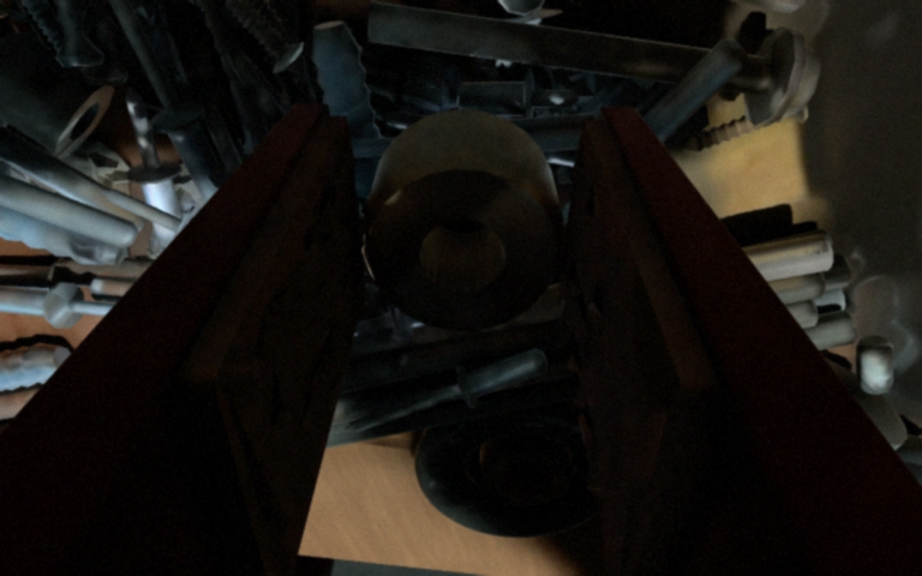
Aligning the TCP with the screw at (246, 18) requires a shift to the left.
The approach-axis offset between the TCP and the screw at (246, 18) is 3 cm.
